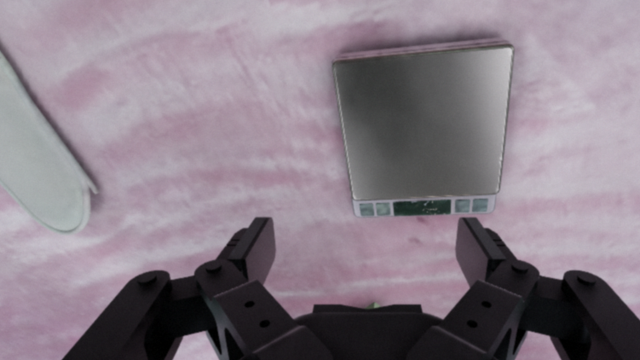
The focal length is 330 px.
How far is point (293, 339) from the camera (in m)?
0.073
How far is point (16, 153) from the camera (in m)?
0.253
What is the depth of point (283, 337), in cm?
7.4
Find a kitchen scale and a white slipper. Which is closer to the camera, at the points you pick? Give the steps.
Kitchen scale: pixel (412, 129), depth ≈ 20.2 cm
White slipper: pixel (7, 134), depth ≈ 24.6 cm
Depths: 20.2 < 24.6
Closer: kitchen scale
